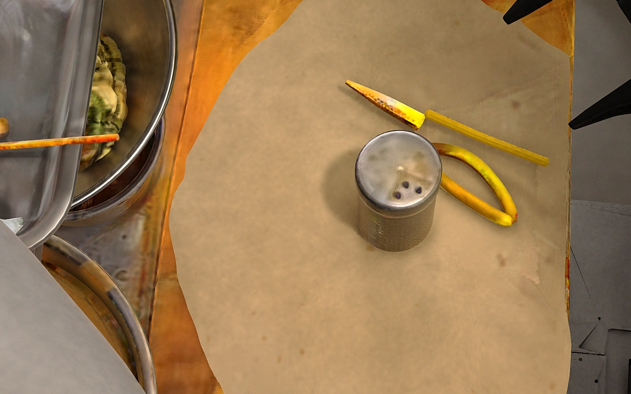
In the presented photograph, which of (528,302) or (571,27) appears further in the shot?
(571,27)

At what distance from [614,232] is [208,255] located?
0.729 meters

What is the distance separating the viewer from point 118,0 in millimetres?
1179

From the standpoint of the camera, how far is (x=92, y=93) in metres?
1.151

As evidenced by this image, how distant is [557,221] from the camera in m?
1.217

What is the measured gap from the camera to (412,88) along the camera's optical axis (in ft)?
4.118

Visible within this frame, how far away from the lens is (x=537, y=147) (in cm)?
123.7

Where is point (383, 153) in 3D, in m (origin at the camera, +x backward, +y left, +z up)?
(-1.117, -0.051, 0.032)

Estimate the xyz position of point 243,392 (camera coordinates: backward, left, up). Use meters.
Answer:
(-1.176, 0.057, -0.155)

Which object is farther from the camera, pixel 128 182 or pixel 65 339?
pixel 128 182

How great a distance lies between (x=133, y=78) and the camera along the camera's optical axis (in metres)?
1.173

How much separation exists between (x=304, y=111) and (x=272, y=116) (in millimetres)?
27

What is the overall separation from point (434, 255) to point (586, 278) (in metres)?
0.606

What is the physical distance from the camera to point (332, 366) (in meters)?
1.182

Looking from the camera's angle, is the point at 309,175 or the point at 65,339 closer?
the point at 65,339

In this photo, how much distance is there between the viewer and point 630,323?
5.754 feet

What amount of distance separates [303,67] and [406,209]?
0.693 feet
